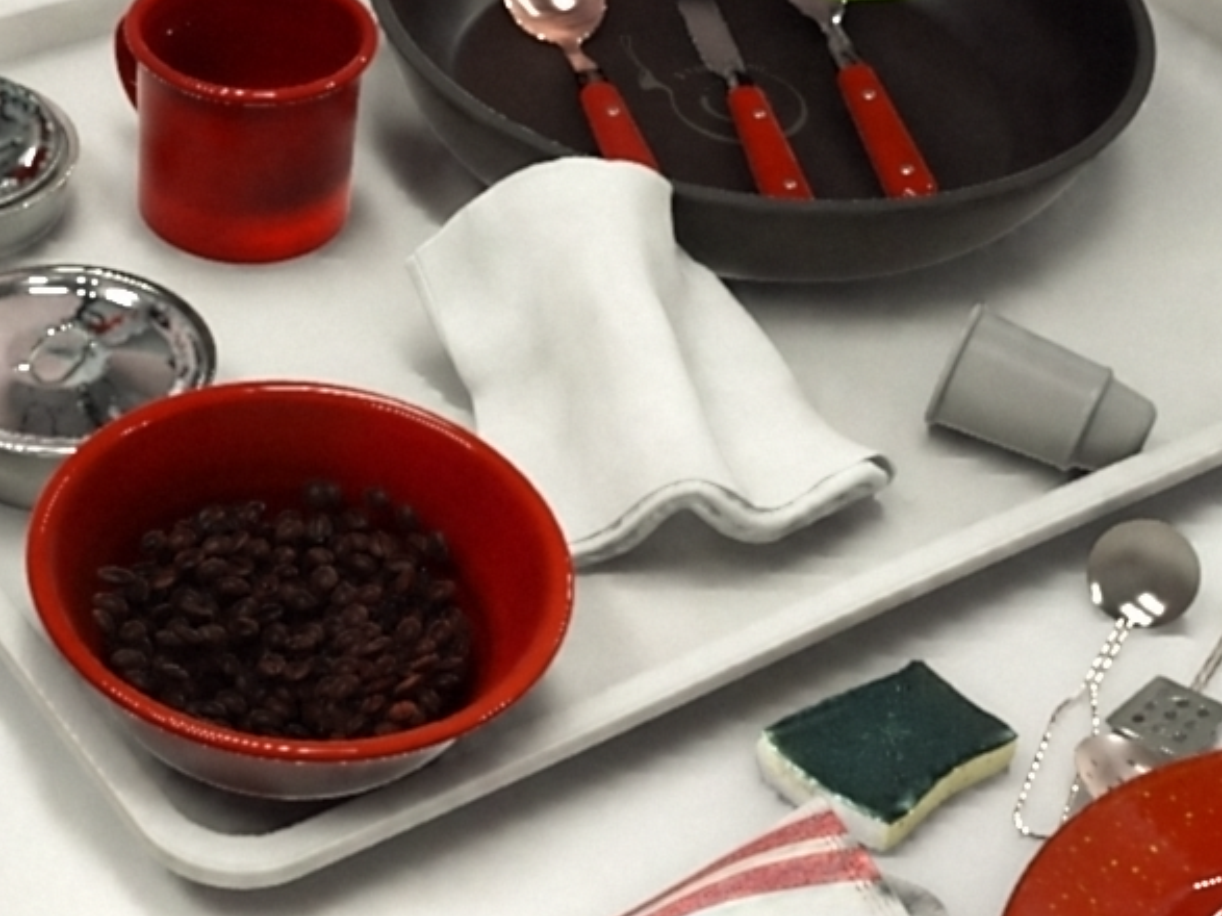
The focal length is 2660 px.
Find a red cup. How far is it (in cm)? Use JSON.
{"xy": [263, 144], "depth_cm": 95.1}
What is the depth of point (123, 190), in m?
1.019
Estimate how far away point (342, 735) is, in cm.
78.3
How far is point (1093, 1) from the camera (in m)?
1.085
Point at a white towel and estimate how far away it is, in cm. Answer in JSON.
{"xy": [573, 302], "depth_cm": 89.5}
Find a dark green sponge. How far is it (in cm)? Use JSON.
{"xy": [902, 762], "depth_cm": 80.6}
